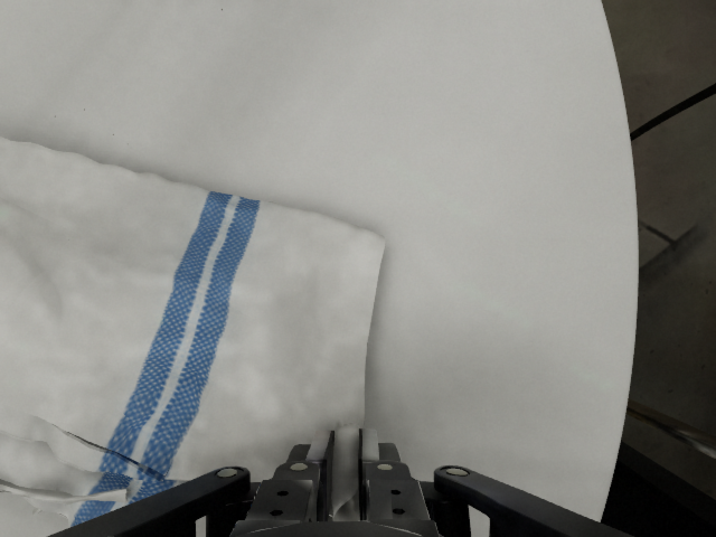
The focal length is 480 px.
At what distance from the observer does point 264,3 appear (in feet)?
0.756

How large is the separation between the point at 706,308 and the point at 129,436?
113.3 centimetres

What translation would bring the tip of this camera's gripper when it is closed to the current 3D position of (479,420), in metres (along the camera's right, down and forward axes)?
(0.065, 0.008, 0.065)

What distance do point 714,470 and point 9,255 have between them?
1.265m

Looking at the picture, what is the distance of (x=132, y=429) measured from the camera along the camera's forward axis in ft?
0.586

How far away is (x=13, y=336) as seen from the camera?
17.8 centimetres

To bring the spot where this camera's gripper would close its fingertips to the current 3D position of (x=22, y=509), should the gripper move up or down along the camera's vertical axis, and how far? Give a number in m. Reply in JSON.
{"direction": "down", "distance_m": 0.047}

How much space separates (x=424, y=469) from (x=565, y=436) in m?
0.074

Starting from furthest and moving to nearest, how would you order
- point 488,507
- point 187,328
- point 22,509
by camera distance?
1. point 22,509
2. point 187,328
3. point 488,507

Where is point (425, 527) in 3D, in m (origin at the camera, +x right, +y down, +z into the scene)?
(0.012, 0.047, 0.087)

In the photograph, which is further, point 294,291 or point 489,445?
point 489,445

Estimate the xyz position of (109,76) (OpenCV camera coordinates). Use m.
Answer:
(-0.117, -0.090, 0.227)

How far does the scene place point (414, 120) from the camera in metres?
0.237

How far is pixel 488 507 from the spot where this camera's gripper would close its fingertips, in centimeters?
7.6

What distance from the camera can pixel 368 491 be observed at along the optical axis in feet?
0.354

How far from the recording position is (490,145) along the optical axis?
240 millimetres

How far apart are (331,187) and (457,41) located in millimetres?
94

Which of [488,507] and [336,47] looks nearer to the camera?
[488,507]

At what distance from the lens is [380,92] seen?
23.5 cm

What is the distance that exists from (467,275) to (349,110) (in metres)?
0.100

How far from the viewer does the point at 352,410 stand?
0.190 metres

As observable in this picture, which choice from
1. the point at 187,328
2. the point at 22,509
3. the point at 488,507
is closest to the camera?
the point at 488,507

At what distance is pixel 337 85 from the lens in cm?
23.4

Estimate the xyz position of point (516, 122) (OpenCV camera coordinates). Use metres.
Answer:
(0.078, -0.072, 0.240)

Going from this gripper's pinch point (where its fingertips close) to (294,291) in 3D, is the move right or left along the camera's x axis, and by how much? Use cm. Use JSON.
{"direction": "left", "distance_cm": 2.3}

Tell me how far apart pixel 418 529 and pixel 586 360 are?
0.632 feet

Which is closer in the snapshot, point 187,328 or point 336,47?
point 187,328
